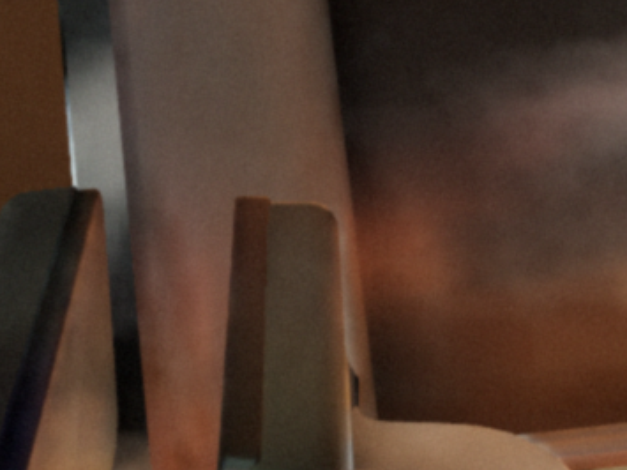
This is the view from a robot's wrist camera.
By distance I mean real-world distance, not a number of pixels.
Work out how far pixel 377,170 is from pixel 269,394. Reply in plain English.

Pixel 377,170 and pixel 269,394 sit about 16.1 centimetres from each other.

between pixel 269,394 and pixel 377,170 which is further from camera
Reply in plain English.

Of pixel 269,394 and pixel 377,170, the more distant from the viewpoint is pixel 377,170.

Compute the depth of pixel 423,198 in camera coordinates. Reply in plain English.

The depth at pixel 423,198 is 23.7 centimetres.

Where along the depth axis is pixel 214,108, counting from the camera? Reply in plain English.

Pixel 214,108 is at a depth of 14.8 centimetres.

Does pixel 377,136 sit beyond the 50 centimetres mark from the camera?

no

What's the camera's distance to pixel 613,204? Reply in plain English.

Pixel 613,204 is at a depth of 23.1 centimetres.

